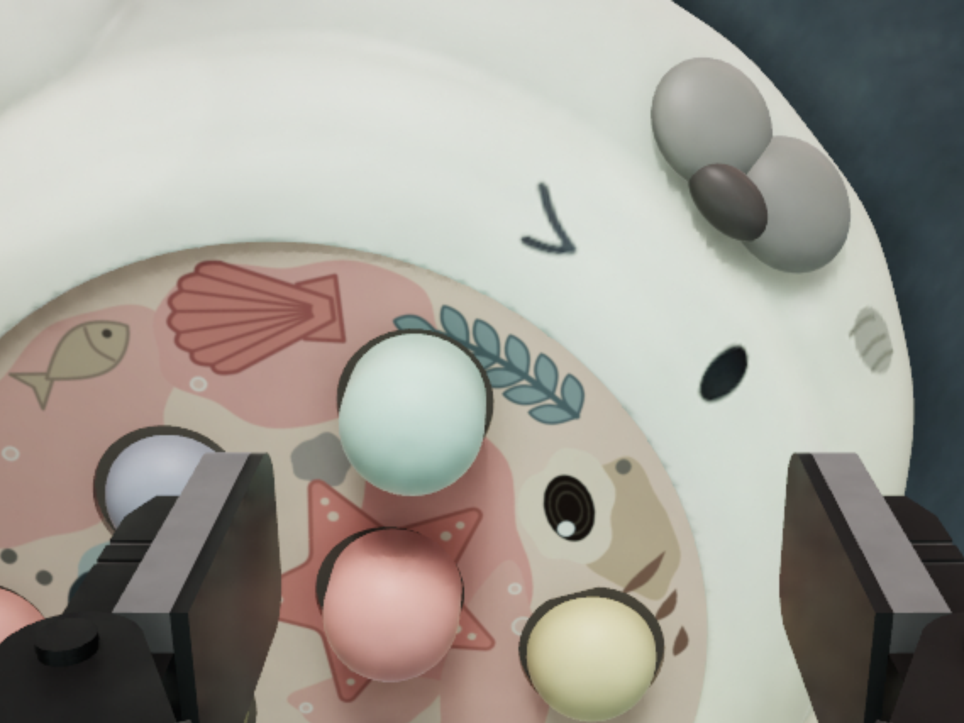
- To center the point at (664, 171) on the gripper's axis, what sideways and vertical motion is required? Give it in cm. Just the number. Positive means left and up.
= (-2.2, +2.6)
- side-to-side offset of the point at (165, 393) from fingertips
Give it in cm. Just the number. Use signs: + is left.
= +5.8
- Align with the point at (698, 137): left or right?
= right
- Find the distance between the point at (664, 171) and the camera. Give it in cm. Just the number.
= 21.3
